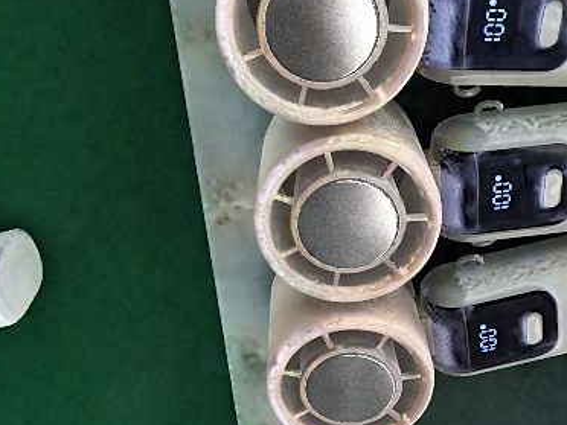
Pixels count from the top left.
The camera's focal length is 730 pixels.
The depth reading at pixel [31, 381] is 32.7 cm.
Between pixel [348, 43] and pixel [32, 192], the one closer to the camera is pixel [348, 43].
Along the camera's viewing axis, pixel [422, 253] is 21.4 cm out.
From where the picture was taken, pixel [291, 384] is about 25.6 cm away.
